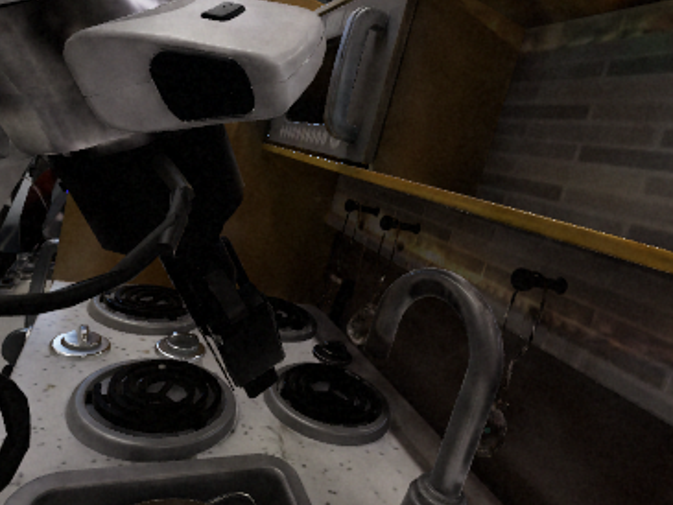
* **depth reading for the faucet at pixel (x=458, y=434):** 252 millimetres
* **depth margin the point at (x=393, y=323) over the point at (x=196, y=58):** 178 millimetres
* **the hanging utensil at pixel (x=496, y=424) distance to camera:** 341 millimetres
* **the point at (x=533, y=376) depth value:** 370 millimetres
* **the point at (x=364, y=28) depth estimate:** 351 millimetres
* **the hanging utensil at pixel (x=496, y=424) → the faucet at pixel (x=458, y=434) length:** 109 millimetres
